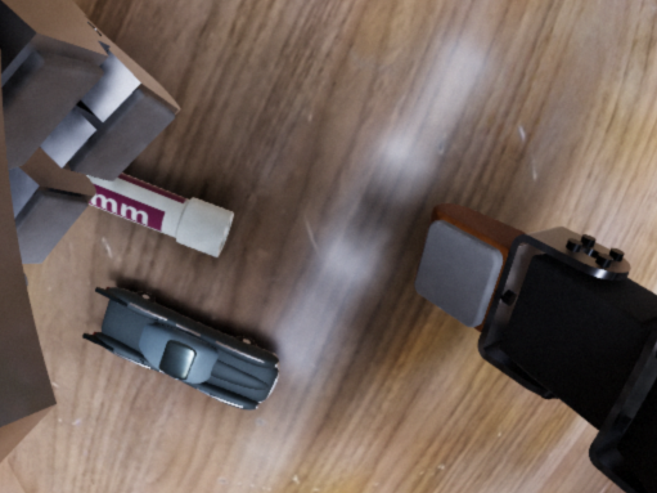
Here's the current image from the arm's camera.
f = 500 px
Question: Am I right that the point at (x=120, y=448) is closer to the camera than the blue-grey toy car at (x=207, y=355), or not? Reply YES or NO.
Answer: NO.

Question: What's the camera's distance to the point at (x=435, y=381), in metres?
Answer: 0.224m.

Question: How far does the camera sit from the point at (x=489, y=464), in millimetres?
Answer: 239mm.

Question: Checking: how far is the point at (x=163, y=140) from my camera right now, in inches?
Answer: 7.6in.

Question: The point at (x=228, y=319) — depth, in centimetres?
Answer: 21.3cm.

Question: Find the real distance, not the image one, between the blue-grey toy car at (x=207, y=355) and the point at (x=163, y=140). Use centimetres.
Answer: 8.9cm.

